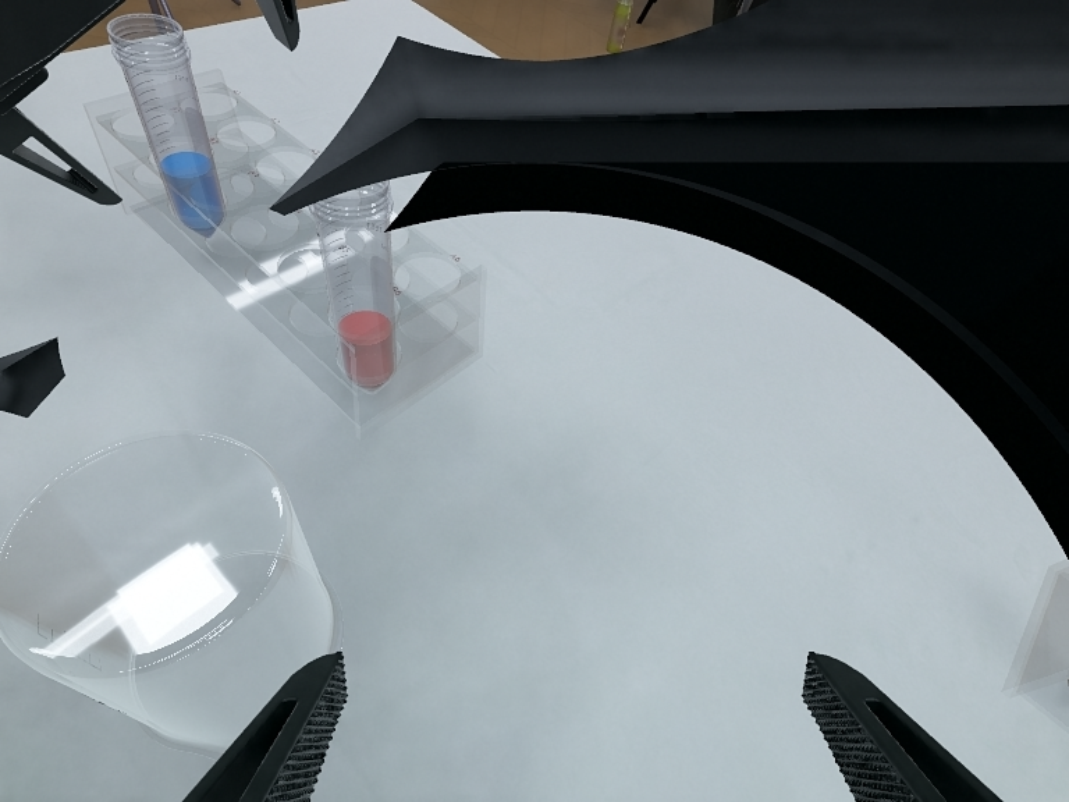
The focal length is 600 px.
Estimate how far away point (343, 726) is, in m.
0.224
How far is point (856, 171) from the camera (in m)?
0.017
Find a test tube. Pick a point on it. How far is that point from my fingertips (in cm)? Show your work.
Where the fingertips would meet: pixel (575, 675), depth ~ 12.3 cm
Test tube: pixel (178, 132), depth ~ 29.4 cm
Ahead = object depth - fingertip depth = 29.4 - 12.3 = 17.1 cm
Right of the fingertips ~ -18.2 cm
Down from the fingertips ~ -18.6 cm
Total distance = sqrt(ahead**2 + right**2 + down**2) = sqrt(17.1**2 + (-18.2)**2 + (-18.6)**2) = 31.1 cm
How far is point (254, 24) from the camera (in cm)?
53.7
